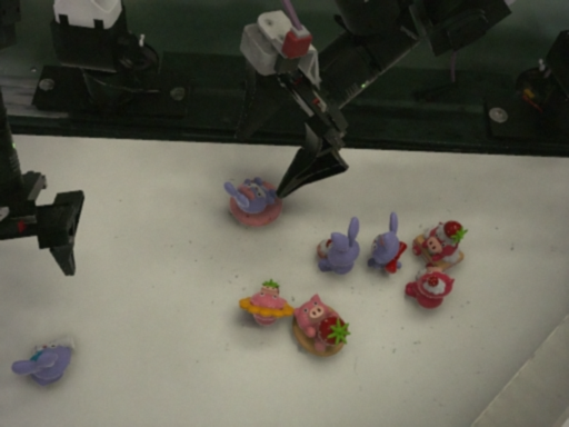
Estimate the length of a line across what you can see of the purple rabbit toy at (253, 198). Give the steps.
True span ≈ 5.8 cm
Endpoints: (248, 179), (262, 225)
Span in the image = √((262 - 248)² + (225 - 179)²) = 48 px
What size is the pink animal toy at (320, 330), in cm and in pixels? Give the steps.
True span ≈ 6.5 cm
Endpoints: (296, 308), (341, 349)
Span in the image = √((341 - 296)² + (349 - 308)²) = 61 px
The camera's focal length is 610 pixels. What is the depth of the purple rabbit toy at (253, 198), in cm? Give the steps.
Distance from the camera = focal length · true span / span in the image = 610 · 5.8 / 48 = 73.7 cm
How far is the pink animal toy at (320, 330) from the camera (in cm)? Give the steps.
Distance from the camera = focal length · true span / span in the image = 610 · 6.5 / 61 = 65.0 cm
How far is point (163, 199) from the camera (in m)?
0.742
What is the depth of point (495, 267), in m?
0.724
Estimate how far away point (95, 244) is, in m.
0.705
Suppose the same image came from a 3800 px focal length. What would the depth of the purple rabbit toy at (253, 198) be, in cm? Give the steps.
Distance from the camera = focal length · true span / span in the image = 3800 · 5.8 / 48 = 459.2 cm
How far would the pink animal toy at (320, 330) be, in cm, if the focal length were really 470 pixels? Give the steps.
Distance from the camera = focal length · true span / span in the image = 470 · 6.5 / 61 = 50.1 cm
